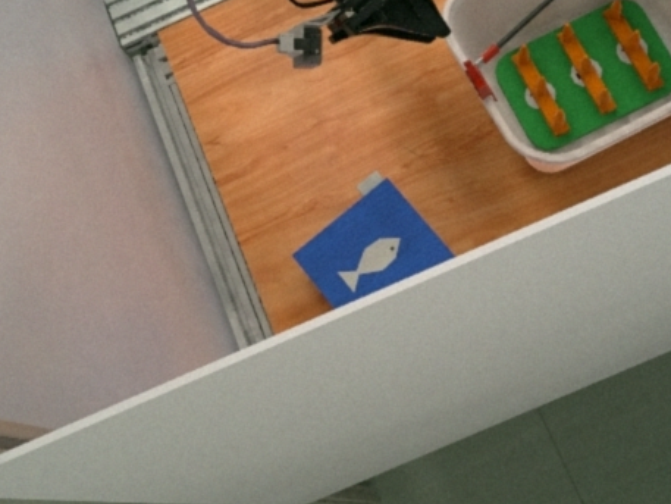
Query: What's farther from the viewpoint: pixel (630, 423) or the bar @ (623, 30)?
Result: Pixel (630, 423).
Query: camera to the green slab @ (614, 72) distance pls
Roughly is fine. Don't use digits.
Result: One hundred fifty-two centimetres.
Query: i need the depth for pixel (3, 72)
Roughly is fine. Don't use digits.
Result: One hundred three centimetres.
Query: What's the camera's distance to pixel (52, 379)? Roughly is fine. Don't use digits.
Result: Eighty-two centimetres.
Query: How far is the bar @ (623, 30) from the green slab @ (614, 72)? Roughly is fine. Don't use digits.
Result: Six centimetres.
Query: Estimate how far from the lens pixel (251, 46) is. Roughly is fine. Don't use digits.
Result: One hundred sixteen centimetres.
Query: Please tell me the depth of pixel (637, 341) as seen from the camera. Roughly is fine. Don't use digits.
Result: One hundred twenty-four centimetres.
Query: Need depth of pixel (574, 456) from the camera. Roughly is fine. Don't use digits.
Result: Two hundred sixteen centimetres.
